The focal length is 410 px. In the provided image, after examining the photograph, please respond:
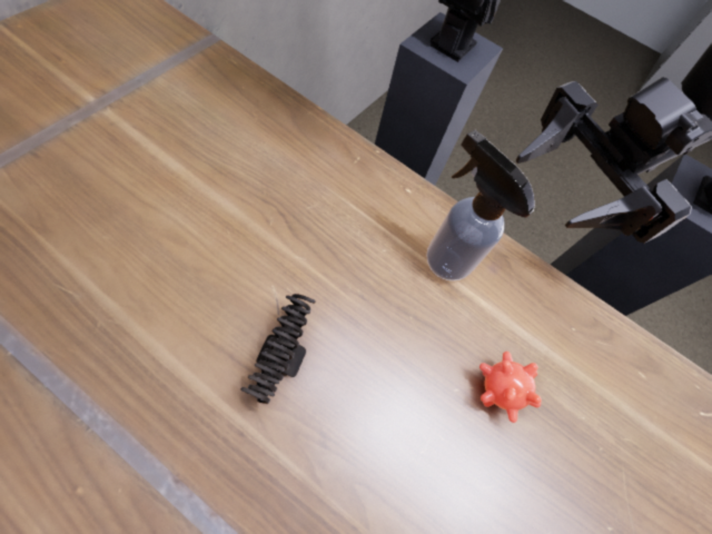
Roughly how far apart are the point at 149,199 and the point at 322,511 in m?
0.40

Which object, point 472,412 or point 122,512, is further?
point 472,412

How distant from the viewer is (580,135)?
46.1cm

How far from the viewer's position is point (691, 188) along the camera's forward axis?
66.2cm

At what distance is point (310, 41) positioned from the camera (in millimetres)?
1249

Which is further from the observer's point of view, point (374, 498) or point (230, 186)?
point (230, 186)

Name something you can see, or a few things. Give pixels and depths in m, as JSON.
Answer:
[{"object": "red spiky ball", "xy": [516, 394], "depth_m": 0.413}, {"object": "black hair clip", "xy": [279, 355], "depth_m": 0.397}, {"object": "clear bottle", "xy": [446, 258], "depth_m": 0.471}]

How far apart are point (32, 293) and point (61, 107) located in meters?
0.27

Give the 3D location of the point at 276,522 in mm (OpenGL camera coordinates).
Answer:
(-73, -233, -377)

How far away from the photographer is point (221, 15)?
3.045 ft

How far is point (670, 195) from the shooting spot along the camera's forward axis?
1.294 feet

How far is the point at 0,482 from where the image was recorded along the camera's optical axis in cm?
36.2

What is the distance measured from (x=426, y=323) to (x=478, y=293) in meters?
0.08

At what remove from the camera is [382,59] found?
170.7 cm

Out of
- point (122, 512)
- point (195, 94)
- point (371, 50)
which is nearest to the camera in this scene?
point (122, 512)

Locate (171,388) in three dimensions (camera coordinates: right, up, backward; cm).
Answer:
(-18.5, -12.3, -41.6)

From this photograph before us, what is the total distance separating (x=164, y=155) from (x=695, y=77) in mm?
600

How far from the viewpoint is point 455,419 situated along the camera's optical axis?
1.449 feet
